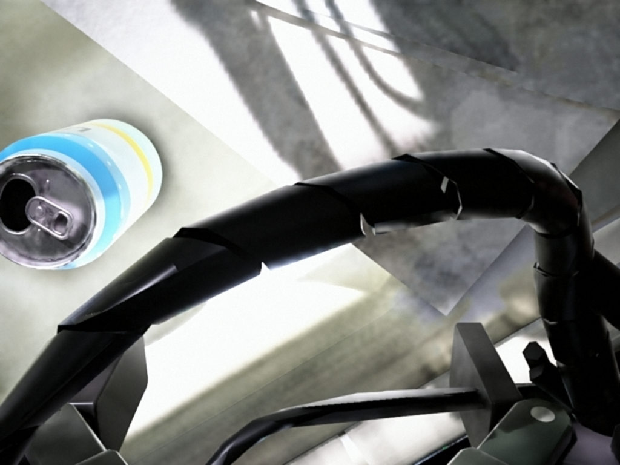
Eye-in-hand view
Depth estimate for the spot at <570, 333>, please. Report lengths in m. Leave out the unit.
0.114

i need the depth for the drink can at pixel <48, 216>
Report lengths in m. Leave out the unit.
0.278

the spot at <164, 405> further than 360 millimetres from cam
No.

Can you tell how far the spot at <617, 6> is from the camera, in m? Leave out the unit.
0.185

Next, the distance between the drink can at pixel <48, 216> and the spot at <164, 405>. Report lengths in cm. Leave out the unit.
10.1

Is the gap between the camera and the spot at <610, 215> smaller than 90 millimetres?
No.

